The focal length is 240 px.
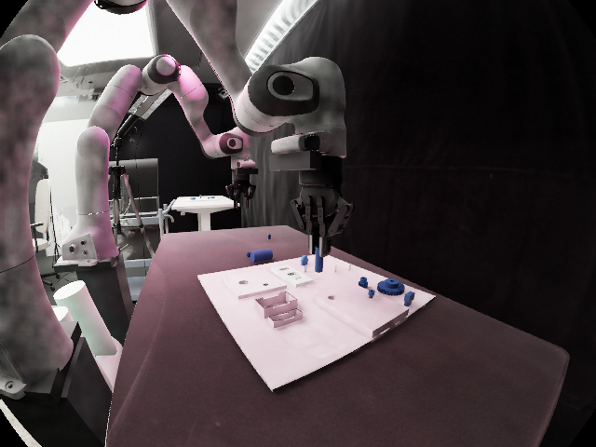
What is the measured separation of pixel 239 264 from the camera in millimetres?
644

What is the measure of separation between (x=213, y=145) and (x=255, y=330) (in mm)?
762

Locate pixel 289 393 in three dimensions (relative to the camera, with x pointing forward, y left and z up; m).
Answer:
(0.227, 0.010, -0.193)

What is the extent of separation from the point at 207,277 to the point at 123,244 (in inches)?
55.57

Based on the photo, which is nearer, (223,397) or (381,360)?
(223,397)

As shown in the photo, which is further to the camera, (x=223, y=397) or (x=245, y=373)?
(x=245, y=373)

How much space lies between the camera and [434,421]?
0.164 meters

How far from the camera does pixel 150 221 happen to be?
59.29 inches

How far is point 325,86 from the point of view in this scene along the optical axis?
0.342 m

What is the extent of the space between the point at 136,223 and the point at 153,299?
136.5 centimetres

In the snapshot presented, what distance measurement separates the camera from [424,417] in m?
0.172

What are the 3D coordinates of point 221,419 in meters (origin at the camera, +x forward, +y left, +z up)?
(0.181, 0.078, -0.200)

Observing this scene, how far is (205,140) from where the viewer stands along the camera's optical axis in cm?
91.4

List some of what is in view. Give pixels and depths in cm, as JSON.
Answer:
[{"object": "task board", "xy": [333, 318], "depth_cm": 38.2}, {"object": "table", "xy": [204, 212], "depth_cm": 203.2}, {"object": "blue disc", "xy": [392, 289], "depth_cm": 46.3}]

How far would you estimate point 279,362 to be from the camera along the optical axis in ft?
0.894

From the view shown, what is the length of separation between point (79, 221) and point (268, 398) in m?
0.692

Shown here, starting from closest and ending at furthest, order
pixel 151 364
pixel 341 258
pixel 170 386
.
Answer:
pixel 170 386 < pixel 151 364 < pixel 341 258

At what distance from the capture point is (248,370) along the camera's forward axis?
262mm
